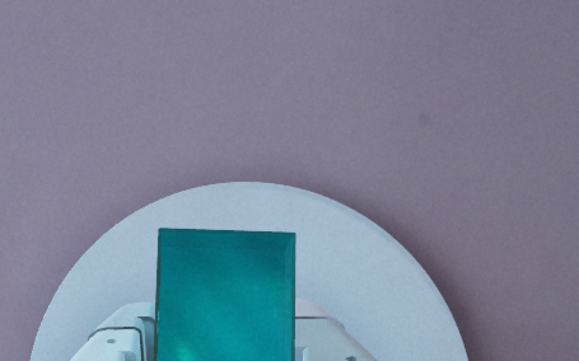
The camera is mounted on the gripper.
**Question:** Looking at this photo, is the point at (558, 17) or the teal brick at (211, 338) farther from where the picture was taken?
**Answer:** The point at (558, 17)

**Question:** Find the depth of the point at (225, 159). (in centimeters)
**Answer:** Roughly 23.8 cm

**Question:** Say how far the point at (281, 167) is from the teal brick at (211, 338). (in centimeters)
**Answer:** Roughly 8.9 cm

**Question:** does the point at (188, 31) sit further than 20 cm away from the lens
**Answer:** Yes

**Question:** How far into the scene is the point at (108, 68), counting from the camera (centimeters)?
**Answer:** Roughly 24.0 cm

